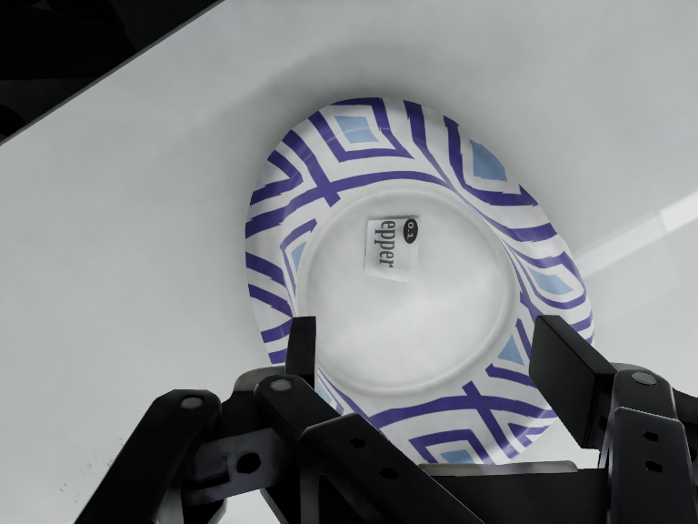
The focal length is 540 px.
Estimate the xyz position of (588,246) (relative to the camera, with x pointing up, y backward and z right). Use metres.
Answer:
(0.007, -0.242, 0.107)

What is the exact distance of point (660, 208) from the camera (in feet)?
0.781

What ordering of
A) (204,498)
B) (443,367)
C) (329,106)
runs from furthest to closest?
1. (443,367)
2. (329,106)
3. (204,498)

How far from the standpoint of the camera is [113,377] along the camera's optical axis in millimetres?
250

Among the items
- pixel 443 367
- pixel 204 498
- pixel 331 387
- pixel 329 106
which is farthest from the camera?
pixel 443 367

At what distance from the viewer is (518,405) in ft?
0.790

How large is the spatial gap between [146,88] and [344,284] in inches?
4.36

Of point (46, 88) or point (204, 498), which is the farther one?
point (46, 88)

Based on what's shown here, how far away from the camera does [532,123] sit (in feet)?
0.732

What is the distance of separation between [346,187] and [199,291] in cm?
8.0

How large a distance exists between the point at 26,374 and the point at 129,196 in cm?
9.9

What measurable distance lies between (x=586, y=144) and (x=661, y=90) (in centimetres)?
3.5

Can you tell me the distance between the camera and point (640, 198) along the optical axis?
236mm

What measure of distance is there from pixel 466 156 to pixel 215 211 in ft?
0.347

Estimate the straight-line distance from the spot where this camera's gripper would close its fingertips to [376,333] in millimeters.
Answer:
70

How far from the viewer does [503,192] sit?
187 millimetres

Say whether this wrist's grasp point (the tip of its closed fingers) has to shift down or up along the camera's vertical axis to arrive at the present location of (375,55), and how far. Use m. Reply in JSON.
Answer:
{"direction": "up", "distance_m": 0.104}

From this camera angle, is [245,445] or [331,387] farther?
[331,387]

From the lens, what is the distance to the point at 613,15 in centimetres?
21.2

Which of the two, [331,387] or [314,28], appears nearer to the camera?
[314,28]

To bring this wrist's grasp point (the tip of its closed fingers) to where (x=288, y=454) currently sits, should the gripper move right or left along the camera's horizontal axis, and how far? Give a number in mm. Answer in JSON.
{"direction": "left", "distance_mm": 36}

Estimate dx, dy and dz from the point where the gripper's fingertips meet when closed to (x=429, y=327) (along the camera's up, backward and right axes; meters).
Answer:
(-0.006, -0.073, 0.014)

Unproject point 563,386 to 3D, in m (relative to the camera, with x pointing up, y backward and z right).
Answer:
(-0.033, -0.146, 0.058)

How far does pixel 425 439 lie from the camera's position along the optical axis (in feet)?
0.814

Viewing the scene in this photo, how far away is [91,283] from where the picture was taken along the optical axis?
0.235 metres

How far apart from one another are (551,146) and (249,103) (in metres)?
0.125

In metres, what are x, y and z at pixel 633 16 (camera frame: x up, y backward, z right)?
(0.096, -0.212, 0.112)
